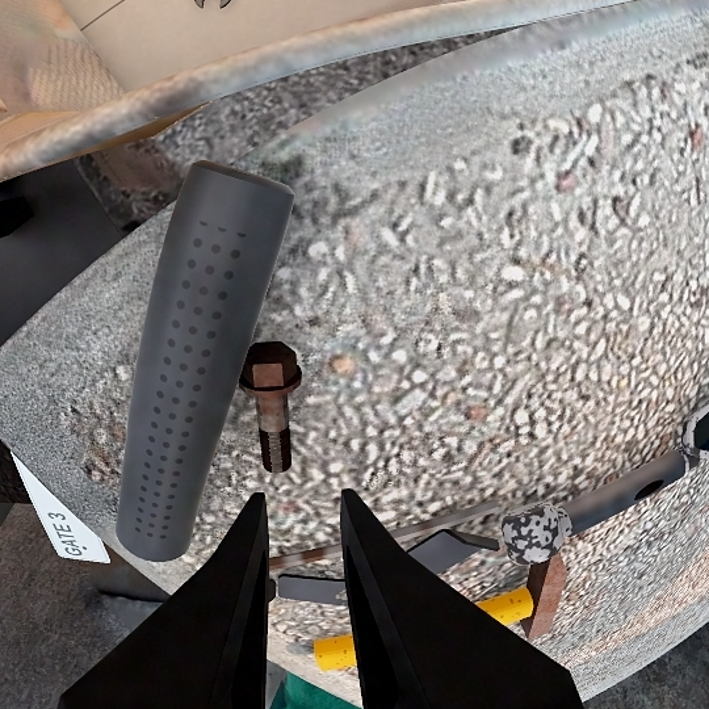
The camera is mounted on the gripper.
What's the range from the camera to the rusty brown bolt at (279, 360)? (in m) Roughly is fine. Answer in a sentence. Measured from the camera, the rusty brown bolt at (279, 360) is 0.11 m away.
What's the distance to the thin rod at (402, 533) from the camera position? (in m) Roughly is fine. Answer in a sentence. By my estimate, the thin rod at (402, 533) is 0.16 m from the camera.
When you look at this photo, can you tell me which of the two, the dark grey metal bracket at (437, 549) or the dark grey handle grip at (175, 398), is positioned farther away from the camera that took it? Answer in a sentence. In this photo, of the dark grey metal bracket at (437, 549) and the dark grey handle grip at (175, 398), the more distant one is the dark grey metal bracket.
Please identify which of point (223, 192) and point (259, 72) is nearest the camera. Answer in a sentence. Of point (223, 192) and point (259, 72), the camera is closer to point (259, 72).
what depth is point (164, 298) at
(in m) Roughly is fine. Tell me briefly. The photo places point (164, 298) at a depth of 0.09 m.
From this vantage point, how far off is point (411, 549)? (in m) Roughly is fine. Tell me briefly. The photo places point (411, 549) at a depth of 0.17 m.
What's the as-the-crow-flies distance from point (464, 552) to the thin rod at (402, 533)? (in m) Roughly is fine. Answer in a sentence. Measured point to point, point (464, 552) and the thin rod at (402, 533) are 0.04 m apart.
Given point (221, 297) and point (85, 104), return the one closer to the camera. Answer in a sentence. Of point (221, 297) and point (85, 104), the shallower in depth is point (221, 297).
